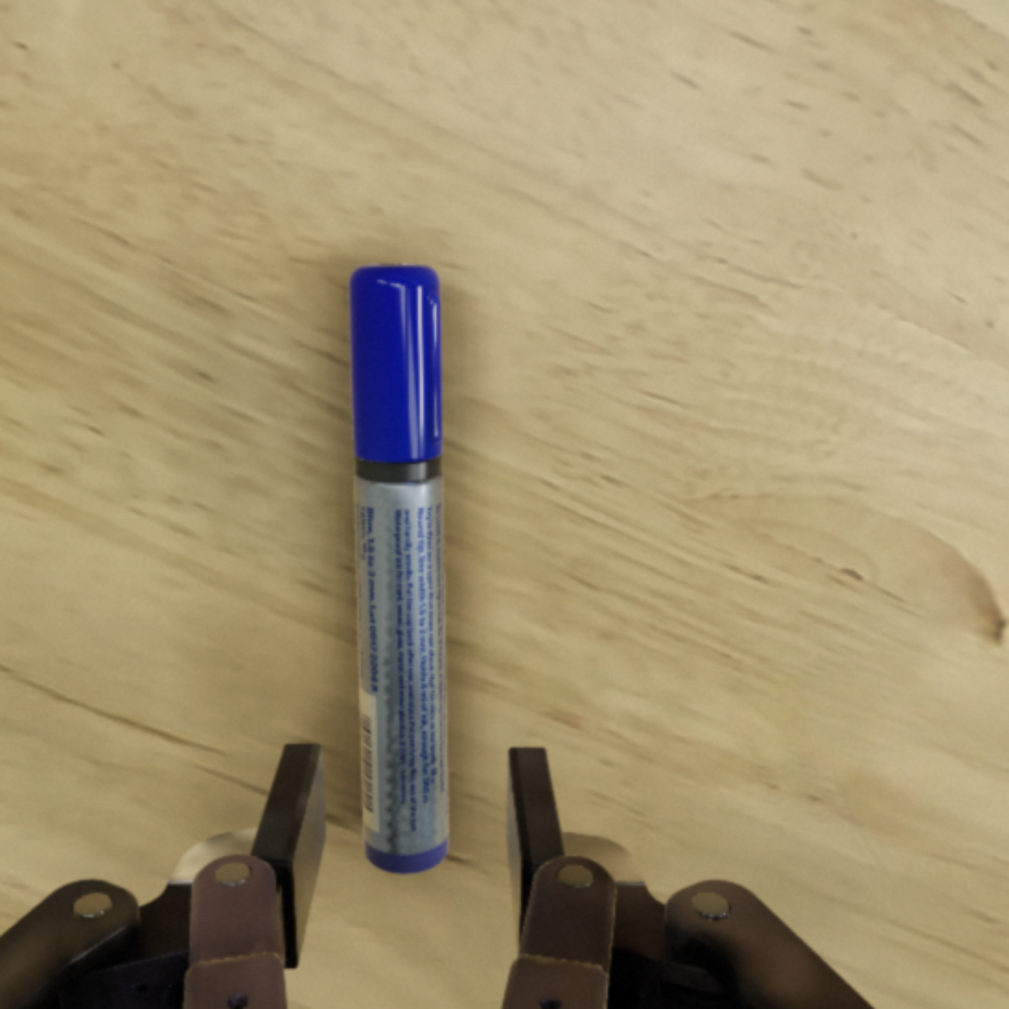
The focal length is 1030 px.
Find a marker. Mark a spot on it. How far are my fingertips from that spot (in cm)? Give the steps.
Where the fingertips would meet: at (414, 786), depth ~ 19.6 cm
Marker: at (405, 746), depth ~ 21.2 cm
Forward = object depth - fingertip depth = 21.2 - 19.6 = 1.6 cm
Right of the fingertips ~ -0.2 cm
Down from the fingertips ~ -0.5 cm
Total distance = sqrt(forward**2 + right**2 + down**2) = sqrt(1.6**2 + (-0.2)**2 + (-0.5)**2) = 1.7 cm
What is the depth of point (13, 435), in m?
0.21
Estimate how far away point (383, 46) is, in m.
0.19
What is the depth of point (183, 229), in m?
0.20
